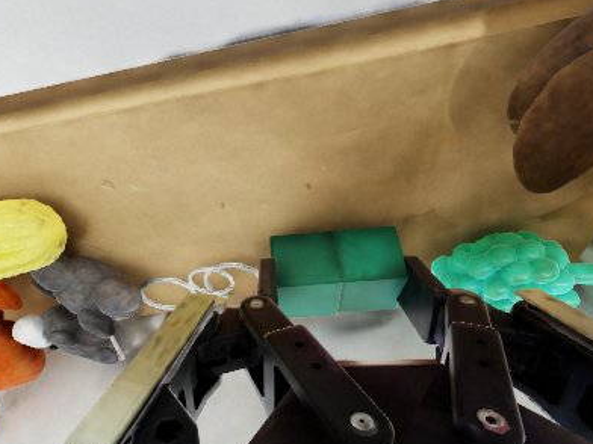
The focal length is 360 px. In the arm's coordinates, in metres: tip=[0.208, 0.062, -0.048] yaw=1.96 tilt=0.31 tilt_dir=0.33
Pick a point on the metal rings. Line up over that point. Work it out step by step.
Metal rings: at (236, 265)
Spot straight below the gripper: (334, 263)
Error right in the picture ~ -0.048 m
Error up in the picture ~ -0.008 m
Picture right, in the arm's axes = (cos(yaw), sin(yaw)) = (cos(1.96), sin(1.96)) = (-0.379, 0.925)
Picture up, in the arm's axes = (-sin(yaw), cos(yaw)) = (-0.925, -0.379)
Move = error right * picture right + error up * picture up = -0.048 * (-0.379, 0.925) + (-0.008) * (-0.925, -0.379) = (0.026, -0.041) m
New position = tip + move = (0.208, 0.062) + (0.026, -0.041) = (0.234, 0.021) m
Distance to move = sqrt(0.026**2 + (-0.041)**2) = 0.049 m
Lined up before the move (within 0.02 m)? 0.049 >= 0.02, so no
